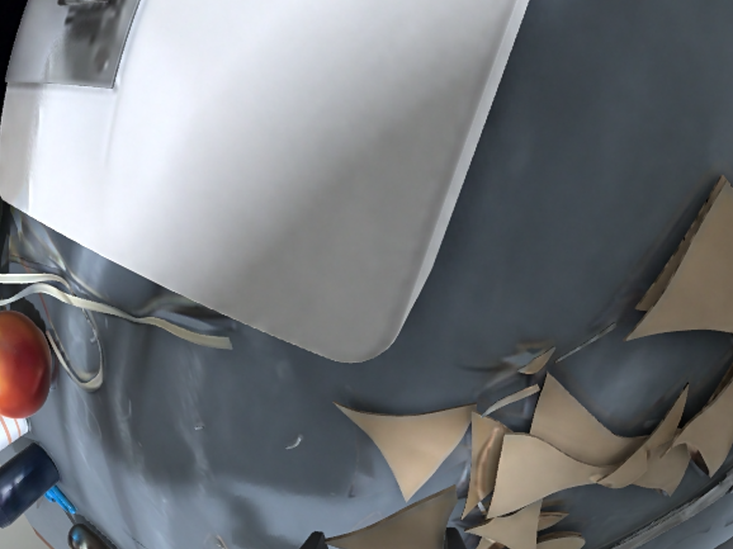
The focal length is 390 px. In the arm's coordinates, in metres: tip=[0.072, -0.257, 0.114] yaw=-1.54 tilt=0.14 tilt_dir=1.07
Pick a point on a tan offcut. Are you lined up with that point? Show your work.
Tan offcut: pixel (537, 471)
Spot straight below the gripper: (409, 436)
Error right in the image ≈ 0.055 m
Error up in the image ≈ -0.012 m
Image right, in the arm's axes = (cos(yaw), sin(yaw)) = (cos(-1.54), sin(-1.54)) = (0.031, -1.000)
Image up, in the arm's axes = (-sin(yaw), cos(yaw)) = (1.000, 0.031)
Move = error right · image right + error up · image up = 0.055 · (0.031, -1.000) + (-0.012) · (1.000, 0.031) = (-0.010, -0.055) m
New position = tip + move = (0.072, -0.257) + (-0.010, -0.055) = (0.062, -0.312) m
Length of the move = √((-0.010)² + (-0.055)²) = 0.056 m
Lined up (within 0.02 m)? 0.056 ≥ 0.02, so no
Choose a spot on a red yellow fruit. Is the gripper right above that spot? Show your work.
Red yellow fruit: pixel (22, 351)
Spot straight below the gripper: (409, 436)
Error right in the image ≈ -0.234 m
Error up in the image ≈ 0.027 m
Image right, in the arm's axes = (cos(yaw), sin(yaw)) = (cos(-1.54), sin(-1.54)) = (0.031, -1.000)
Image up, in the arm's axes = (-sin(yaw), cos(yaw)) = (1.000, 0.031)
Move = error right · image right + error up · image up = -0.234 · (0.031, -1.000) + 0.027 · (1.000, 0.031) = (0.020, 0.235) m
New position = tip + move = (0.072, -0.257) + (0.020, 0.235) = (0.092, -0.022) m
Length of the move = √(0.020² + 0.235²) = 0.236 m
Lined up (within 0.02 m)? 0.236 ≥ 0.02, so no
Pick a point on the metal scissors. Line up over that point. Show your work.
Metal scissors: pixel (675, 515)
Spot straight below the gripper: (409, 436)
Error right in the image ≈ 0.144 m
Error up in the image ≈ -0.057 m
Image right, in the arm's axes = (cos(yaw), sin(yaw)) = (cos(-1.54), sin(-1.54)) = (0.031, -1.000)
Image up, in the arm's axes = (-sin(yaw), cos(yaw)) = (1.000, 0.031)
Move = error right · image right + error up · image up = 0.144 · (0.031, -1.000) + (-0.057) · (1.000, 0.031) = (-0.053, -0.146) m
New position = tip + move = (0.072, -0.257) + (-0.053, -0.146) = (0.019, -0.403) m
Length of the move = √((-0.053)² + (-0.146)²) = 0.155 m
Lined up before moving (within 0.02 m)? 0.155 ≥ 0.02, so no
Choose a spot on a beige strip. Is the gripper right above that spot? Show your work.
Beige strip: pixel (168, 326)
Spot straight below the gripper: (409, 436)
Error right in the image ≈ -0.107 m
Error up in the image ≈ 0.046 m
Image right, in the arm's axes = (cos(yaw), sin(yaw)) = (cos(-1.54), sin(-1.54)) = (0.031, -1.000)
Image up, in the arm's axes = (-sin(yaw), cos(yaw)) = (1.000, 0.031)
Move = error right · image right + error up · image up = -0.107 · (0.031, -1.000) + 0.046 · (1.000, 0.031) = (0.043, 0.108) m
New position = tip + move = (0.072, -0.257) + (0.043, 0.108) = (0.115, -0.149) m
Length of the move = √(0.043² + 0.108²) = 0.116 m
Lined up (within 0.02 m)? 0.116 ≥ 0.02, so no
